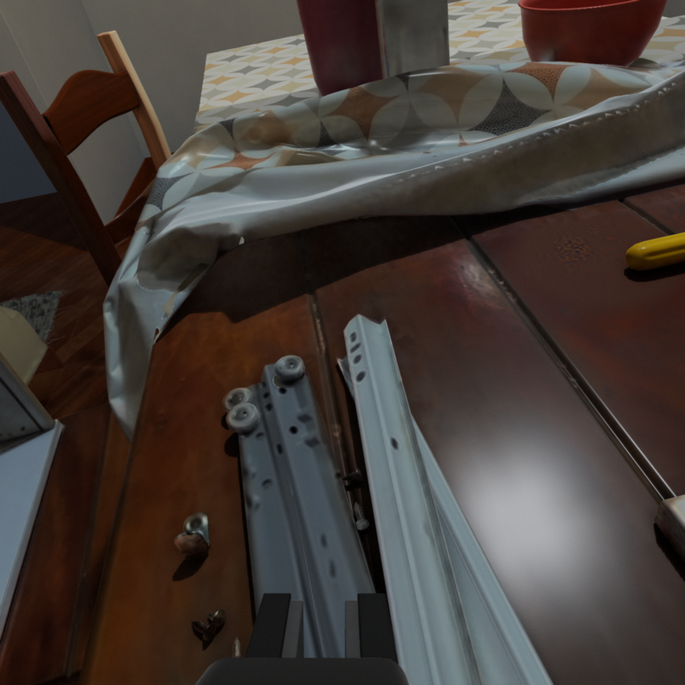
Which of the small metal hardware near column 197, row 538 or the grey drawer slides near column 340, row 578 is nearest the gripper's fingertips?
The grey drawer slides

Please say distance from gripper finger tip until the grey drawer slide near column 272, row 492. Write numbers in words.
One hundred twenty-four millimetres

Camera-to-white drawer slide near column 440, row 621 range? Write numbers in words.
One hundred eighty-five millimetres

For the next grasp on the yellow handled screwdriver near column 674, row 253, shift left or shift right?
Right

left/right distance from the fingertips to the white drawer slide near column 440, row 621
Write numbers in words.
Thirty-nine millimetres right

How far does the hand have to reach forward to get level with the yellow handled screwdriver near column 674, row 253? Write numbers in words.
Two hundred twenty-six millimetres

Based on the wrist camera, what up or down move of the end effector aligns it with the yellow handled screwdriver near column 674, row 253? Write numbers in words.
One hundred millimetres up

